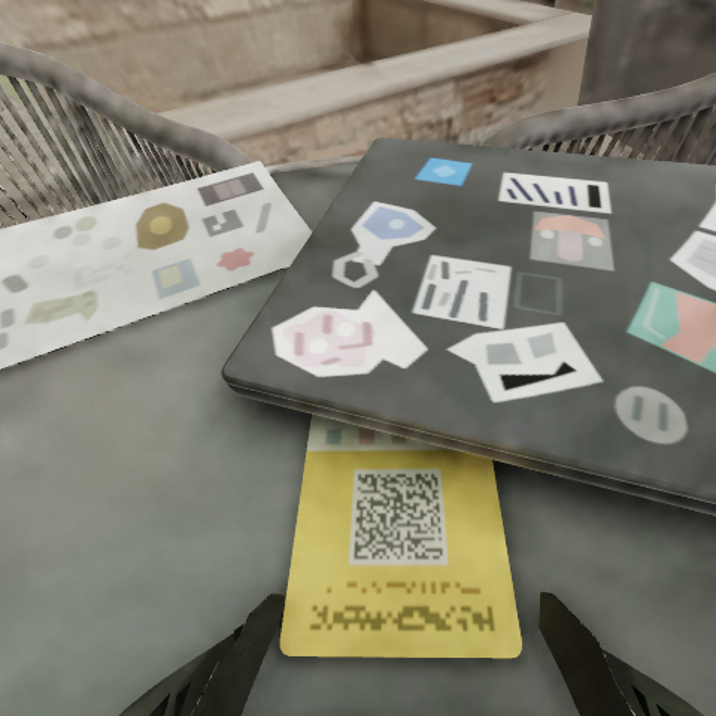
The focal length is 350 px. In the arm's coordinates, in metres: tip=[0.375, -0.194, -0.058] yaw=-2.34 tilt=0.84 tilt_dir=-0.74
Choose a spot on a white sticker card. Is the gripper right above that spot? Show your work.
White sticker card: at (90, 297)
Spot straight below the gripper: (400, 599)
Gap right in the picture ≈ -0.193 m
Gap up in the picture ≈ 0.156 m
Picture right, in the arm's axes = (cos(yaw), sin(yaw)) = (cos(-2.34), sin(-2.34)) = (-0.696, -0.718)
Picture up, in the arm's axes = (-sin(yaw), cos(yaw)) = (0.718, -0.696)
Move = gap right · picture right + gap up · picture up = -0.193 · (-0.696, -0.718) + 0.156 · (0.718, -0.696) = (0.246, 0.030) m
New position = tip + move = (0.375, -0.194) + (0.246, 0.030) = (0.621, -0.164) m
Length of the move = √(0.246² + 0.030²) = 0.248 m
Lined up (within 0.02 m)? 0.248 ≥ 0.02, so no
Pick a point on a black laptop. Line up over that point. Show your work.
Black laptop: at (676, 328)
Spot straight below the gripper: (400, 599)
Gap right in the picture ≈ 0.127 m
Gap up in the picture ≈ 0.102 m
Picture right, in the arm's axes = (cos(yaw), sin(yaw)) = (cos(-2.34), sin(-2.34)) = (-0.696, -0.718)
Picture up, in the arm's axes = (-sin(yaw), cos(yaw)) = (0.718, -0.696)
Move = gap right · picture right + gap up · picture up = 0.127 · (-0.696, -0.718) + 0.102 · (0.718, -0.696) = (-0.015, -0.162) m
New position = tip + move = (0.375, -0.194) + (-0.015, -0.162) = (0.360, -0.356) m
Length of the move = √((-0.015)² + (-0.162)²) = 0.163 m
Already lined up (within 0.02 m)? 0.163 ≥ 0.02, so no
